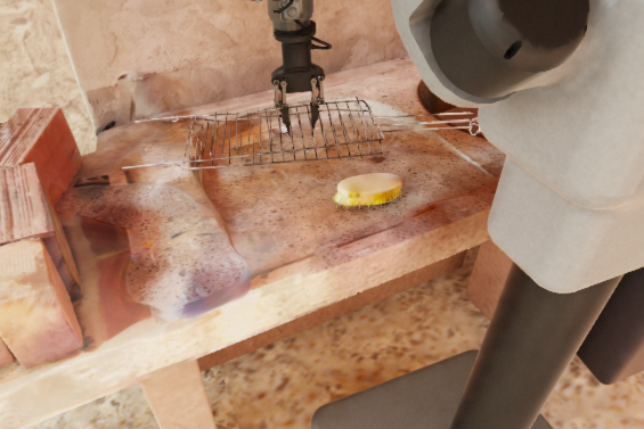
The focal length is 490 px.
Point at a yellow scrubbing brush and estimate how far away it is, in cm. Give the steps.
Pixel: (383, 182)
Edges: (335, 194), (401, 186)
Size in the image = √((401 - 335)² + (194 - 186)²) = 66 px
True size ≈ 11.2 cm
Distance = focal length × true size / size in the image = 490 × 11.2 / 66 = 83.2 cm
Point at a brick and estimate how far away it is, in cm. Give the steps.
Pixel: (14, 287)
Edges: (0, 247), (53, 359)
Size in the image = √((53 - 0)² + (359 - 247)²) = 124 px
True size ≈ 15.5 cm
Distance = focal length × true size / size in the image = 490 × 15.5 / 124 = 61.2 cm
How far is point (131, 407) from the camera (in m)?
1.618
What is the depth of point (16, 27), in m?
1.355
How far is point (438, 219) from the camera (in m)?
0.794
